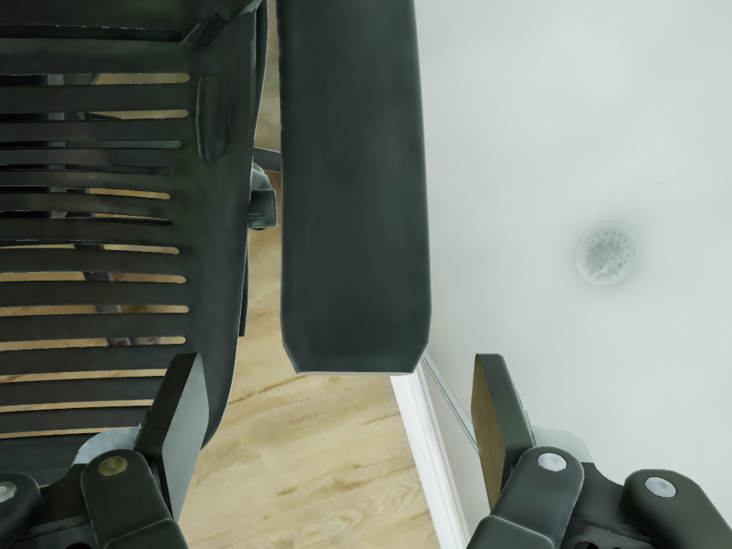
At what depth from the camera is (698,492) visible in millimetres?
121

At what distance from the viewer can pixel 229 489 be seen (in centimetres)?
110.2

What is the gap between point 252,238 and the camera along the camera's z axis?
100.0cm

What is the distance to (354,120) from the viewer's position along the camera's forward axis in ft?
0.72

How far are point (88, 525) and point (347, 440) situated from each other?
1014 millimetres

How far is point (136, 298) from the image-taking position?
1.731 ft

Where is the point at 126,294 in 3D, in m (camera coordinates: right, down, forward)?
(-0.190, 0.016, 0.528)

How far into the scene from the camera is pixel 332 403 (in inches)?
42.86

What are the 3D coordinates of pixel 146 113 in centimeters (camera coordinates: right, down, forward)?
(-30.8, -22.5, 93.3)

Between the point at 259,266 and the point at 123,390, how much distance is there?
0.49 meters

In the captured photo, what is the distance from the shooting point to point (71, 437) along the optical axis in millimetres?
548

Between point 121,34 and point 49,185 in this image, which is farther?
point 49,185

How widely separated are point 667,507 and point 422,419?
1.01 meters

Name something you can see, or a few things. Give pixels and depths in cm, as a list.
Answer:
- black chair (353, 300): 20.9 cm

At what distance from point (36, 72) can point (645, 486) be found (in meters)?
0.51

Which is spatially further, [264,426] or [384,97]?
[264,426]

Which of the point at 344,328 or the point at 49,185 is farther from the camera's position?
the point at 49,185

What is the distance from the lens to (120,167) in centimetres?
60.2
